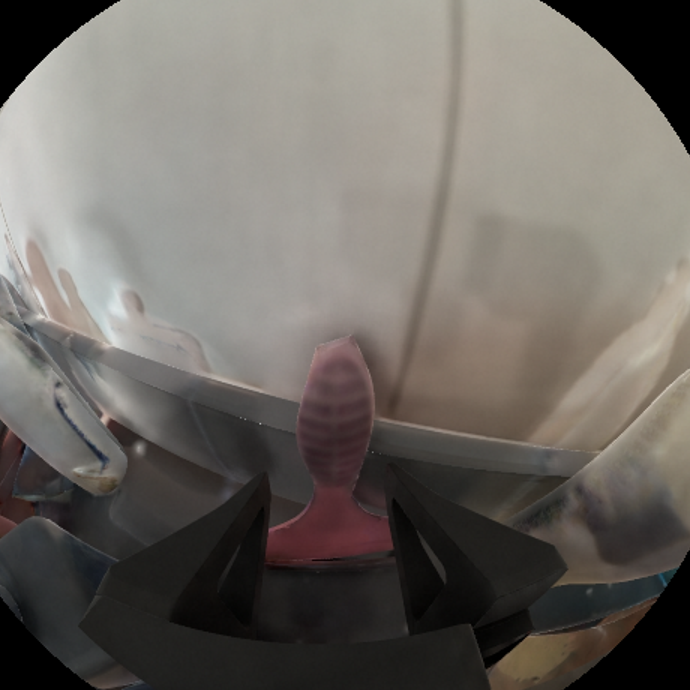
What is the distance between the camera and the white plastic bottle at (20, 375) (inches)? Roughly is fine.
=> The depth is 4in.
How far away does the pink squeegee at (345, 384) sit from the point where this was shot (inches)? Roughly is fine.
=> Estimated at 4in.
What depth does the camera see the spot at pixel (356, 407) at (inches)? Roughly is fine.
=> It's 4in away.
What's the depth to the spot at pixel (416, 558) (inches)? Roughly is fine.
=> I'd say 3in.
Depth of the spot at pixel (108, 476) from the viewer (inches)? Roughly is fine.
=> It's about 7in away.
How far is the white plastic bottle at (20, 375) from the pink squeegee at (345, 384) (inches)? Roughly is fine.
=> ~8in
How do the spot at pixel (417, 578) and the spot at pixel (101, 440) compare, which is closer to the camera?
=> The closer one is the spot at pixel (417, 578).
